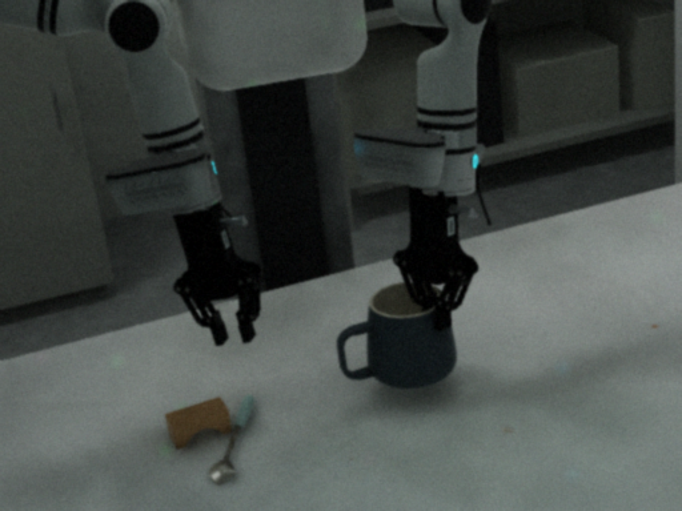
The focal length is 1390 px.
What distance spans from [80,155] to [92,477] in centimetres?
186.3

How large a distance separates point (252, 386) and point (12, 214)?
5.914 ft

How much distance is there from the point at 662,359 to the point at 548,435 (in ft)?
0.585

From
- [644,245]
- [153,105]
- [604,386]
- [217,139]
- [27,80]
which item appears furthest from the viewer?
[27,80]

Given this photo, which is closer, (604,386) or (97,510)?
(97,510)

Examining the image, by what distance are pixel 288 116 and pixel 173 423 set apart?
548 millimetres

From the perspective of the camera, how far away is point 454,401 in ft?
4.676

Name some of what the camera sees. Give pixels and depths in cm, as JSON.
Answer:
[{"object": "dark blue mug", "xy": [413, 334], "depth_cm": 138.3}, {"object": "spoon", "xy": [216, 470], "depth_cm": 134.9}, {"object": "light brown block", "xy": [217, 415], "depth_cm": 140.6}]

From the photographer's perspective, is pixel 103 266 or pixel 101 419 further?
pixel 103 266

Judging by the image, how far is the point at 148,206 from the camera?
1.280m

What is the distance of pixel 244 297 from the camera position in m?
1.394

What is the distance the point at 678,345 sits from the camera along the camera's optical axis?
4.831ft

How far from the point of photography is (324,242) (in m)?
1.896

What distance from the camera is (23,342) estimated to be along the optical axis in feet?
10.466

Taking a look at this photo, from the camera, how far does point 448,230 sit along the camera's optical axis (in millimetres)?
1351

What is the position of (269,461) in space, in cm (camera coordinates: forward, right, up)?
(136.8, -7.0, -20.2)

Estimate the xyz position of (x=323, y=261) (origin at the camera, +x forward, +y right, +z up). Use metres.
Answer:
(1.908, -0.025, -0.008)

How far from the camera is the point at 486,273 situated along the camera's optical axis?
166.1 cm
